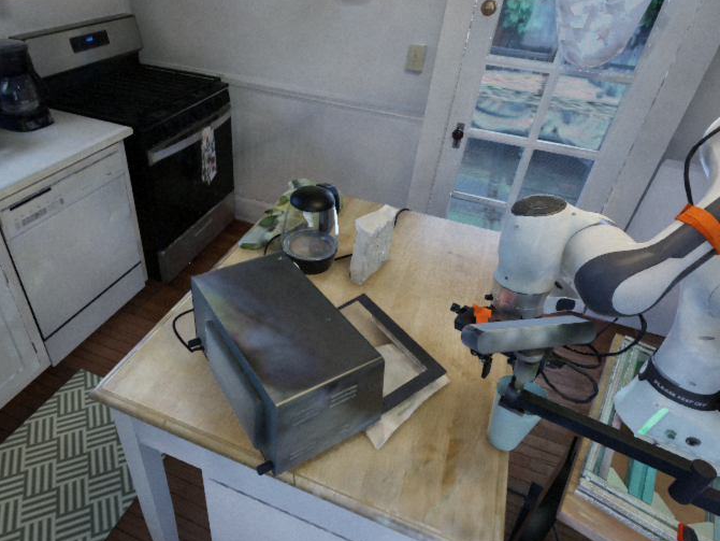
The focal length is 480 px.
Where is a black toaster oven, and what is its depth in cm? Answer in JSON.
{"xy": [284, 379], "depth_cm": 74.1}
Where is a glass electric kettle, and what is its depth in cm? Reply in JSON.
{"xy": [302, 238], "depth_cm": 121.9}
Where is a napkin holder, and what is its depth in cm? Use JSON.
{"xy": [375, 258], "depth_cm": 127.4}
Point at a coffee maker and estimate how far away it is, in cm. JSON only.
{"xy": [28, 125], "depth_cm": 194.4}
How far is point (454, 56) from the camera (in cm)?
220.0
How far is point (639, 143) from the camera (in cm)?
209.2
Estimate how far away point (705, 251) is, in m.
0.589
